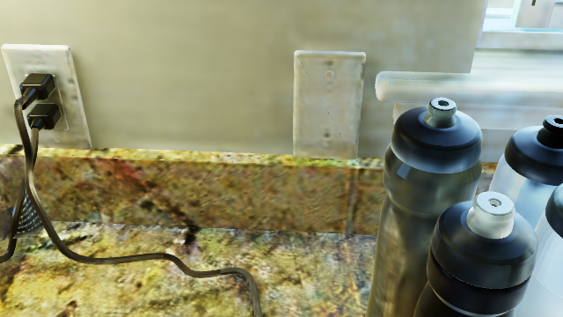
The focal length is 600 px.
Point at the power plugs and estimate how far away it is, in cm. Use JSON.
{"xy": [40, 82], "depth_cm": 60.1}
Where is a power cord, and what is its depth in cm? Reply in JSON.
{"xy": [258, 305], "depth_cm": 60.7}
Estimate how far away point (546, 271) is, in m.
0.43
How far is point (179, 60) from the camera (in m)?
0.61
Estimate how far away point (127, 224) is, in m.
0.72
